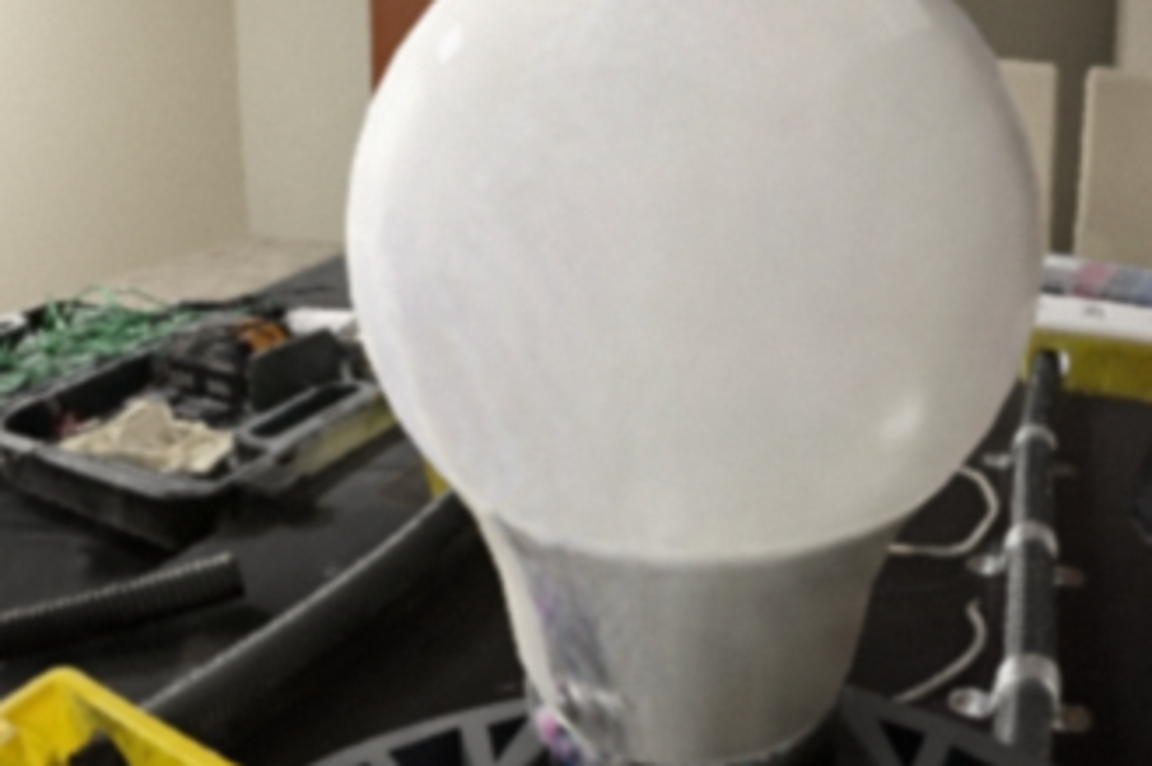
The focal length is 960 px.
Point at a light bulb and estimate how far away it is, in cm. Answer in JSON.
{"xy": [803, 190], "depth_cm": 5.4}
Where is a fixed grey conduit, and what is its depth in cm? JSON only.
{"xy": [1041, 711], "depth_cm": 28.6}
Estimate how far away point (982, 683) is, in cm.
33.1
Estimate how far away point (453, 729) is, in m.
0.09
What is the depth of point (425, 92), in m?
0.06
